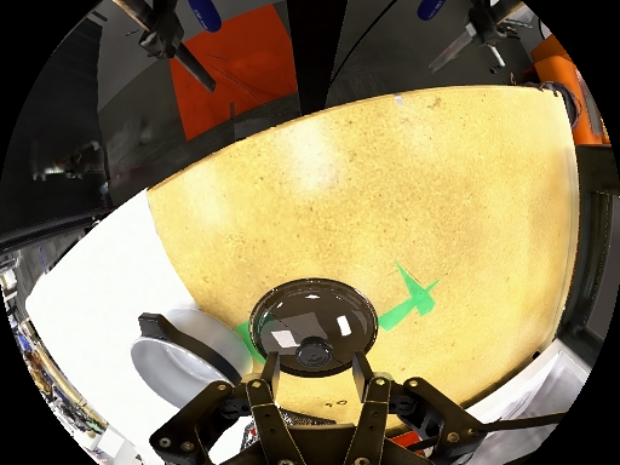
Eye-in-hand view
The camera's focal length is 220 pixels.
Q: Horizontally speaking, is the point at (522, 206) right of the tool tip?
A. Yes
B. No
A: A. Yes
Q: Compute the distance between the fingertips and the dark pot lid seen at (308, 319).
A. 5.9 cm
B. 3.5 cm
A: B. 3.5 cm
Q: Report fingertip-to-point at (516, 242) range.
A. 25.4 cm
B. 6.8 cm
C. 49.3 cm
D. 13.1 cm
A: A. 25.4 cm
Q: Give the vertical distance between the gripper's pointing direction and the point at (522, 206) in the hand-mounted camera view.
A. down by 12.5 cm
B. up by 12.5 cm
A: B. up by 12.5 cm
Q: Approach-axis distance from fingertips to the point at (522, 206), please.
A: 1.9 cm.
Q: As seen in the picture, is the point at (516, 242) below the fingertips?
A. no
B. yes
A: A. no
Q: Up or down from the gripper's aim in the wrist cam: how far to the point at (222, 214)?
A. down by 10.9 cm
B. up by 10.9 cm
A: B. up by 10.9 cm
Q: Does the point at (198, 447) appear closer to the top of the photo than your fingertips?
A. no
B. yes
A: A. no
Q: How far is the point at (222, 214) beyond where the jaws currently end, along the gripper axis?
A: 2.4 cm.
